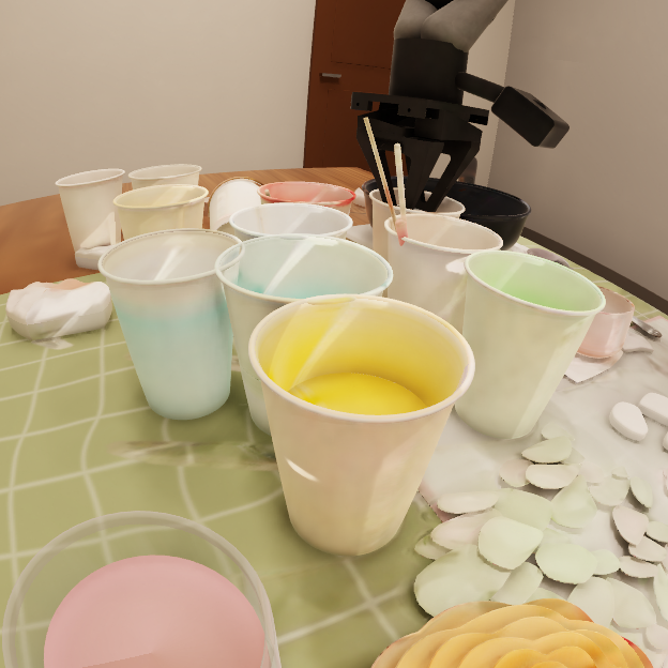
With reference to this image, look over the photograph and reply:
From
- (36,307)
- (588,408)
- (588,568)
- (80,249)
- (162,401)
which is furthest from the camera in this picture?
(80,249)

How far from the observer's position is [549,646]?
0.095 meters

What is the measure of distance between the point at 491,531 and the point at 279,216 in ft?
0.794

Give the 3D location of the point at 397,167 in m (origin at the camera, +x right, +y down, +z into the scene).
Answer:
(0.032, -0.086, 0.220)

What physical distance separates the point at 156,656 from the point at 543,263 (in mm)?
266

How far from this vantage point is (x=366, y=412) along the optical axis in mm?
175

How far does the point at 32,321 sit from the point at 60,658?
27.2 cm

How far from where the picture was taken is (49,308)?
296mm

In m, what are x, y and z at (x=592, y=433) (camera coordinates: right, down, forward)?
(0.164, 0.062, 0.248)

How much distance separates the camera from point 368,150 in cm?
32.0

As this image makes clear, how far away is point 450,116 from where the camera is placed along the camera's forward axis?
28.4 cm

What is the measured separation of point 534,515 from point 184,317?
0.630 ft

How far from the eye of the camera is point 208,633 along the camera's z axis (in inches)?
4.17

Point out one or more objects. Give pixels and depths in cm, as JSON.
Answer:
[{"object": "cup", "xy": [353, 433], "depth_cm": 12.5}]

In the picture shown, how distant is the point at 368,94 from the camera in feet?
0.933

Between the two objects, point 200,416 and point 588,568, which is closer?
point 588,568

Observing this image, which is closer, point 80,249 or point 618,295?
point 618,295

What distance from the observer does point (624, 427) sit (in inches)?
9.56
